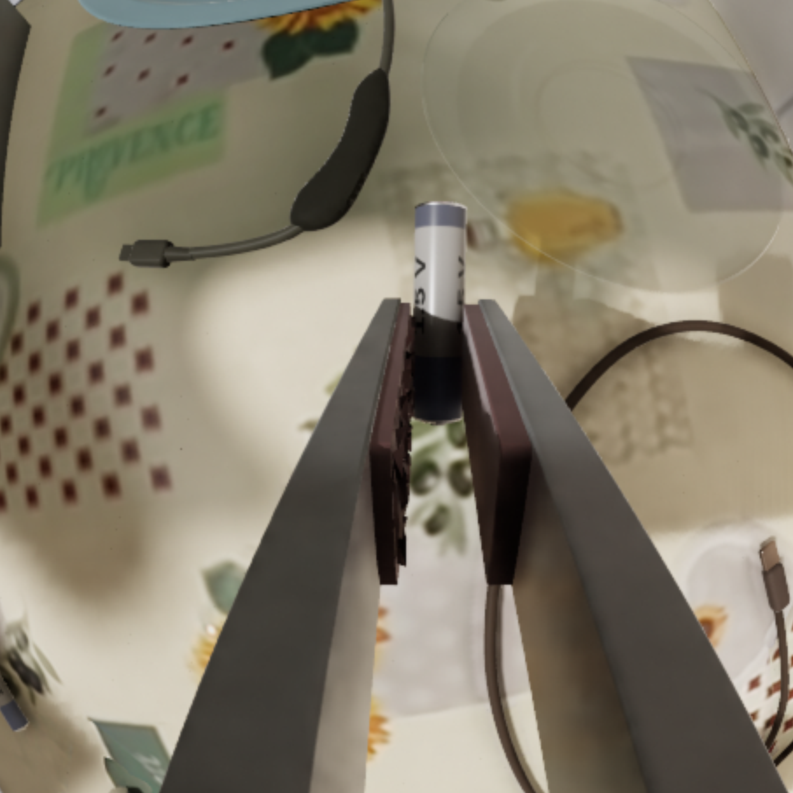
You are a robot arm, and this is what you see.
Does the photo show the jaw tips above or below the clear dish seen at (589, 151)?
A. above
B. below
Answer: B.
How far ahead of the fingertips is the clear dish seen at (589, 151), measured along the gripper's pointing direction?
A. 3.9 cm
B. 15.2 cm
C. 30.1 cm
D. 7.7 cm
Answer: D.
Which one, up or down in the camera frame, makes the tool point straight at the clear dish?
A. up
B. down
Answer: A.
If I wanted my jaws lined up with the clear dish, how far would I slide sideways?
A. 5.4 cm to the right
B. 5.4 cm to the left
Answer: A.
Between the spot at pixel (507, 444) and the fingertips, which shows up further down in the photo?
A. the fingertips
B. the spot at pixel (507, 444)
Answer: B.
